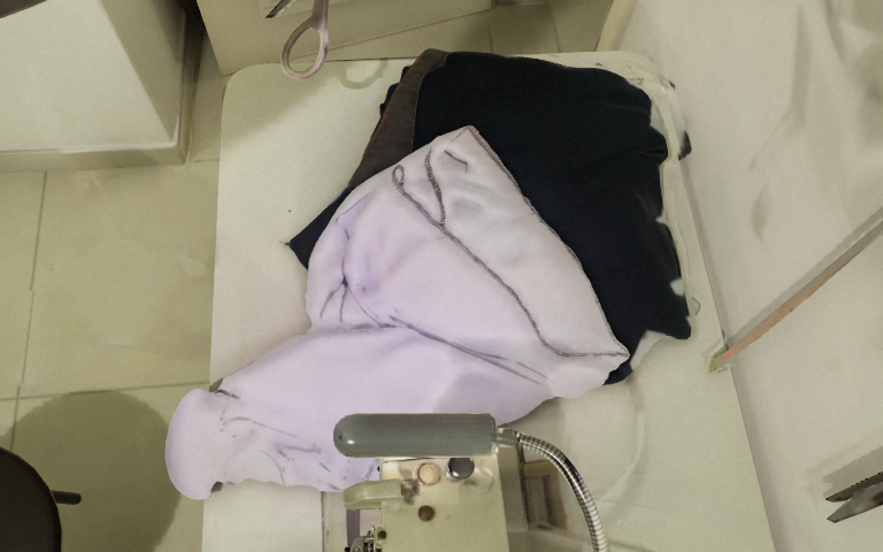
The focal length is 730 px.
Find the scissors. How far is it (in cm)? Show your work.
Pixel: (319, 9)
Edge pixels: (292, 77), (328, 4)
Size in pixels = √((328 - 292)² + (77 - 4)²) = 81 px
Real size ≈ 7.3 cm
Distance from the camera = focal length × real size / size in pixels = 730 × 7.3 / 81 = 65.8 cm
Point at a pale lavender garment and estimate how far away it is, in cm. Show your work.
Pixel: (521, 330)
Edge pixels: (164, 454), (559, 239)
Size in pixels = √((559 - 164)² + (454 - 239)²) = 450 px
Real size ≈ 40.0 cm
Distance from the camera = focal length × real size / size in pixels = 730 × 40.0 / 450 = 64.9 cm
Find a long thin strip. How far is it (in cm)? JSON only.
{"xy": [878, 229], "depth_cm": 46.3}
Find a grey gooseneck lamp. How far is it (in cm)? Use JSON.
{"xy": [485, 435], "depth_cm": 40.5}
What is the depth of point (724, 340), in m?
0.737
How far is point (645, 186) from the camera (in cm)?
74.0
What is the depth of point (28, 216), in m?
1.606
